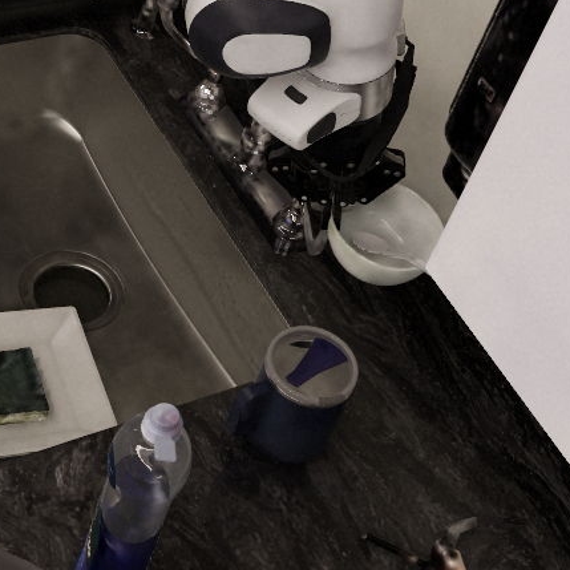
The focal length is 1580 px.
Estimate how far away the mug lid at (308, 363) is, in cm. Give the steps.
True size ≈ 8.8 cm
Opposite edges: (270, 344), (354, 386)
Apparent size = √((354 - 270)² + (386 - 344)²) = 94 px
Distance = focal length × true size / apparent size = 1580 × 8.8 / 94 = 147.9 cm
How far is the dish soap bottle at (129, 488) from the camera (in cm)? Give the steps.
True size ≈ 5.4 cm
Opposite edges: (105, 481), (171, 501)
Apparent size = √((171 - 105)² + (501 - 481)²) = 69 px
Distance = focal length × true size / apparent size = 1580 × 5.4 / 69 = 123.7 cm
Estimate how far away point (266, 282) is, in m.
1.67
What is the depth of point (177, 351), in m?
1.76
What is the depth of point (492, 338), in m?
1.05
